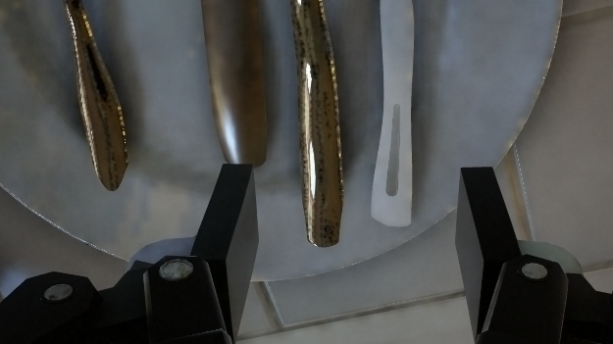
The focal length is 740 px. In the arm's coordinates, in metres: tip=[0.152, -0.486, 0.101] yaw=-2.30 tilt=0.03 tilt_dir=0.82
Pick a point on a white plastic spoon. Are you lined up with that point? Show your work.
White plastic spoon: pixel (389, 178)
Spot straight below the gripper: (365, 66)
Gap right in the picture ≈ 0.009 m
Gap up in the picture ≈ -0.035 m
Picture right, in the arm's axes = (cos(yaw), sin(yaw)) = (cos(-2.30), sin(-2.30)) = (-0.666, -0.746)
Picture up, in the arm's axes = (-sin(yaw), cos(yaw)) = (0.746, -0.666)
Move = gap right × picture right + gap up × picture up = 0.009 × (-0.666, -0.746) + (-0.035) × (0.746, -0.666) = (-0.032, 0.017) m
Goal = tip + move = (0.152, -0.486) + (-0.032, 0.017) = (0.120, -0.469) m
Distance to move = √((-0.032)² + 0.017²) = 0.036 m
Lined up (within 0.02 m)? 0.036 ≥ 0.02, so no
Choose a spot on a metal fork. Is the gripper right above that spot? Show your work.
Metal fork: pixel (325, 108)
Spot straight below the gripper: (365, 66)
Gap right in the picture ≈ -0.013 m
Gap up in the picture ≈ -0.011 m
Picture right, in the arm's axes = (cos(yaw), sin(yaw)) = (cos(-2.30), sin(-2.30)) = (-0.666, -0.746)
Picture up, in the arm's axes = (-sin(yaw), cos(yaw)) = (0.746, -0.666)
Move = gap right × picture right + gap up × picture up = -0.013 × (-0.666, -0.746) + (-0.011) × (0.746, -0.666) = (0.000, 0.017) m
Goal = tip + move = (0.152, -0.486) + (0.000, 0.017) = (0.152, -0.469) m
Distance to move = √(0.000² + 0.017²) = 0.017 m
Lined up (within 0.02 m)? 0.017 < 0.02, so yes
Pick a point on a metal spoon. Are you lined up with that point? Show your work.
Metal spoon: pixel (108, 144)
Spot straight below the gripper: (365, 66)
Gap right in the picture ≈ -0.090 m
Gap up in the picture ≈ -0.027 m
Picture right, in the arm's axes = (cos(yaw), sin(yaw)) = (cos(-2.30), sin(-2.30)) = (-0.666, -0.746)
Picture up, in the arm's axes = (-sin(yaw), cos(yaw)) = (0.746, -0.666)
Move = gap right × picture right + gap up × picture up = -0.090 × (-0.666, -0.746) + (-0.027) × (0.746, -0.666) = (0.040, 0.085) m
Goal = tip + move = (0.152, -0.486) + (0.040, 0.085) = (0.192, -0.401) m
Distance to move = √(0.040² + 0.085²) = 0.094 m
Lined up (within 0.02 m)? 0.094 ≥ 0.02, so no
